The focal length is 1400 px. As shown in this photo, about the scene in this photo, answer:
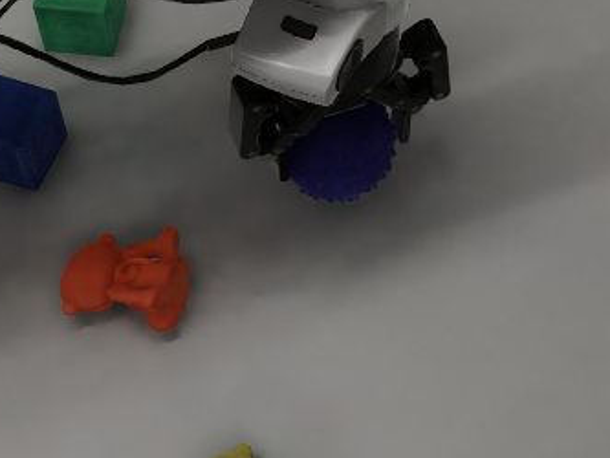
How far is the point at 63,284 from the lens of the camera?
3.114 ft

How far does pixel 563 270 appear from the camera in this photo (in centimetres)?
97.8

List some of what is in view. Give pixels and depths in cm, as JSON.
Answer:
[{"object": "blue block", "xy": [30, 130], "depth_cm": 98.2}, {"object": "orange toy", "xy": [118, 277], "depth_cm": 93.9}]

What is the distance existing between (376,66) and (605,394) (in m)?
0.271

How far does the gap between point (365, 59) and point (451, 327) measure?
0.212 metres

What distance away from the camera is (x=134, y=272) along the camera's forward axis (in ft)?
3.079

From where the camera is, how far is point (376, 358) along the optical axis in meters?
0.946

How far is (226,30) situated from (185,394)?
1.018 ft

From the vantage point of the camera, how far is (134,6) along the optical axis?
43.71 inches

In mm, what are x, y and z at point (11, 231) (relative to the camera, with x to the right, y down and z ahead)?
(-207, 2, 1003)

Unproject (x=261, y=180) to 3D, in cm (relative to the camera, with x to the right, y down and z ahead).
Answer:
(-3.2, -3.5, 102.2)

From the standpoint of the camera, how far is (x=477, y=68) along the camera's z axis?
1.073 m

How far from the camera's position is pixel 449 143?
1.036 m

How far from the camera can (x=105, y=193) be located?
3.343ft
